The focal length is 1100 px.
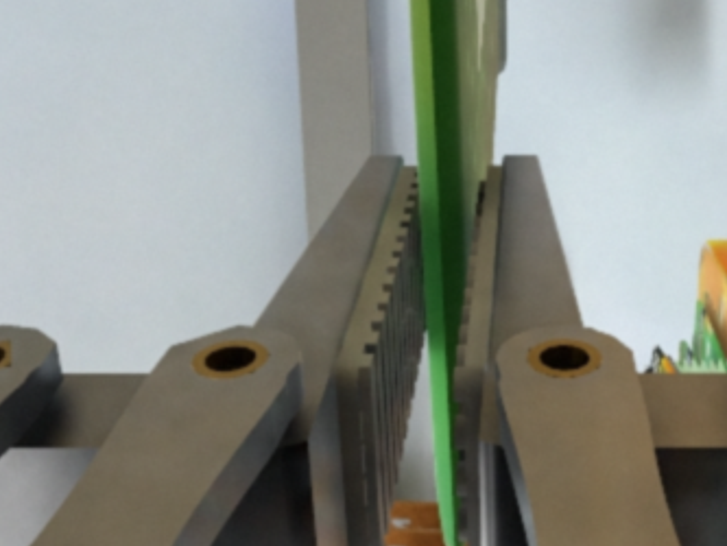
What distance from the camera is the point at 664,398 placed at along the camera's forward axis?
8.9 cm

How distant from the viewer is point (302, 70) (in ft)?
3.28

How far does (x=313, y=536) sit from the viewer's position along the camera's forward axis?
92 mm

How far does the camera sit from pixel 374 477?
105mm

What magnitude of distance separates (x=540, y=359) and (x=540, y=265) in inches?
1.06

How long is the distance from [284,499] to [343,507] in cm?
1.6

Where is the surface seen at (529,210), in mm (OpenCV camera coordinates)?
(19, -7, 127)

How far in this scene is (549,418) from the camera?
8.0 cm

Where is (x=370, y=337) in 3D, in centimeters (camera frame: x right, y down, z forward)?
(0.1, 0.6, 10.5)

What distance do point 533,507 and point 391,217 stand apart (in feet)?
0.21

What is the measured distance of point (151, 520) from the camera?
7.4 cm

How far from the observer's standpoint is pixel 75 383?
0.326ft

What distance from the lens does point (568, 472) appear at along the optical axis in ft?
0.24

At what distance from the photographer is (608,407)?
8.0cm

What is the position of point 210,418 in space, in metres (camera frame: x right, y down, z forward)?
(-0.011, 0.010, 0.084)
